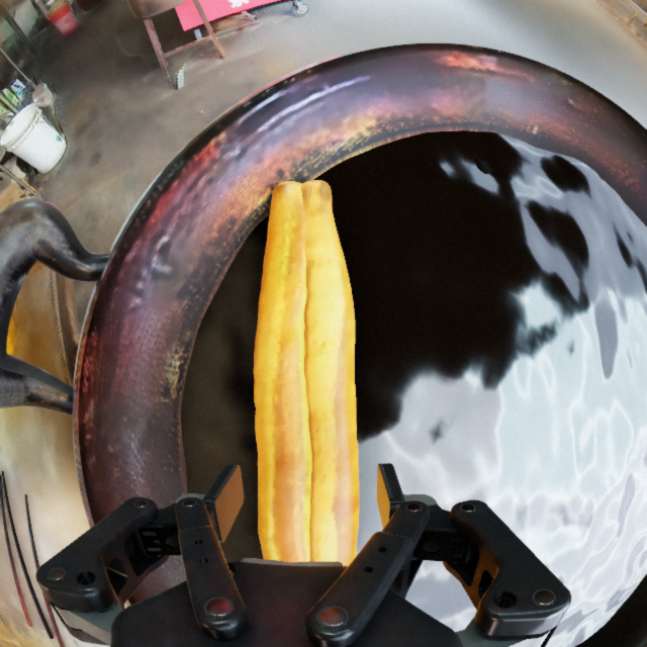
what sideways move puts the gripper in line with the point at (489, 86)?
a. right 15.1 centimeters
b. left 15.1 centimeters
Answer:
a. right 15.1 centimeters
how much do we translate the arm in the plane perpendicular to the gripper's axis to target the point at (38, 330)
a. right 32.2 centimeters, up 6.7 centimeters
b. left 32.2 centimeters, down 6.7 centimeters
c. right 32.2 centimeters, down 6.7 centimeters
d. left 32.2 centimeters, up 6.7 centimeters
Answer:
d. left 32.2 centimeters, up 6.7 centimeters
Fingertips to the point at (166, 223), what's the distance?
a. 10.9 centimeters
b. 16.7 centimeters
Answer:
b. 16.7 centimeters
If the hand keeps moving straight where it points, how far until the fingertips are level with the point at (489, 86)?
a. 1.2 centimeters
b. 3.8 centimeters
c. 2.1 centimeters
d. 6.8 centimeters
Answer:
d. 6.8 centimeters
